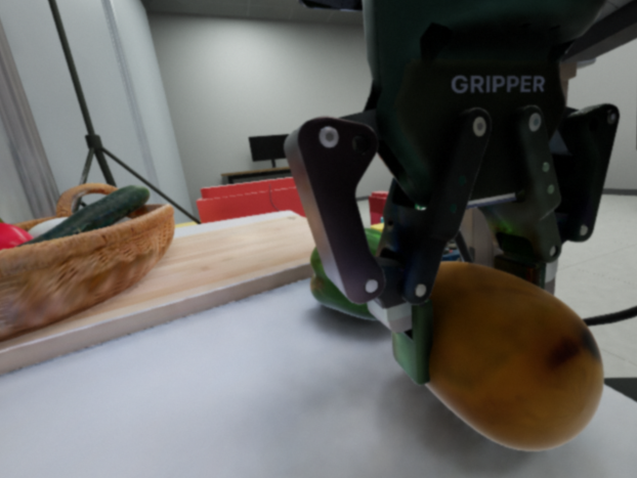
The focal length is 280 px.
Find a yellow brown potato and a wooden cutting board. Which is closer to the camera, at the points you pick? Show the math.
Yellow brown potato: pixel (515, 336), depth ≈ 9.2 cm
Wooden cutting board: pixel (272, 261), depth ≈ 34.7 cm
Compare the depths: 9.2 < 34.7
Closer to the camera: yellow brown potato
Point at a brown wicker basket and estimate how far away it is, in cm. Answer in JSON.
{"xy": [30, 297], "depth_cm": 22.2}
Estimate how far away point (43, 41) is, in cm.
119.5
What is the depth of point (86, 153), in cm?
137.6
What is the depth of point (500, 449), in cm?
12.1
